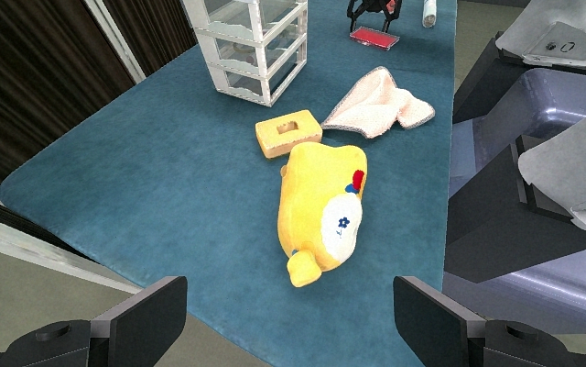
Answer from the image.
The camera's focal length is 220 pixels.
Query: Is it a move to the right to line the TCP up with the white drawer organizer seen at column 258, row 72? Write 1 for yes and 0 for no.
Result: 0
Query: Along the gripper's forward direction, how far do the fingertips have left to the white drawer organizer seen at column 258, row 72? Tell me briefly.
Result: I'd say 12.2 inches.
Query: Find the gripper displacement, left-right and up-down in the camera view, that aligns it with the yellow sponge seen at column 295, row 125. Tell me briefly.
Result: 0.2 inches to the right and 7.1 inches up, roughly.
Query: Please state the horizontal and vertical adjustment that aligns the gripper's axis with the spot at column 288, row 348. Tell me briefly.
Result: Adjust 0.1 inches to the left and 4.7 inches down.
Query: Along the approach direction, how far must the gripper still advance to reach the yellow sponge seen at column 295, row 125? Tell me briefly.
Result: 11.8 inches in the pointing direction.
Query: Find the left/right offset of the pink washcloth seen at column 358, row 106 relative to the tips of the gripper. Tell me briefly.
Result: Close to 5.2 inches to the right.
Query: displacement to the spot at column 157, row 210, fingertip origin, gripper axes
Tell me briefly.
Result: Estimate: 8.1 inches to the left, 1.1 inches up and 9.5 inches forward.
